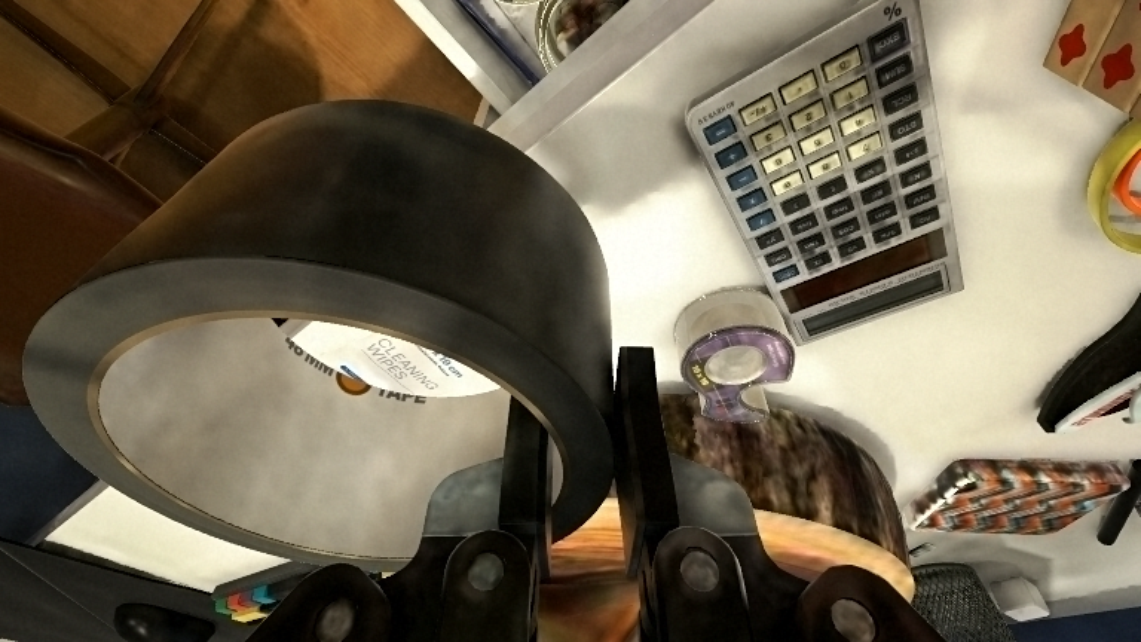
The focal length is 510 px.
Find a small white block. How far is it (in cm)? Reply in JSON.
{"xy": [1009, 596], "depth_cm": 46.6}
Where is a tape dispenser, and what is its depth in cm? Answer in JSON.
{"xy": [715, 324], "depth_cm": 22.3}
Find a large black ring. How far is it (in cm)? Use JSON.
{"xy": [416, 231], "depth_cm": 7.0}
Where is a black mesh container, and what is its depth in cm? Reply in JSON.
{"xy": [960, 572], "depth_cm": 45.6}
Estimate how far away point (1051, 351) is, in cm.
25.9
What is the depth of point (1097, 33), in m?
0.143
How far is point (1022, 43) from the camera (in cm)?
16.1
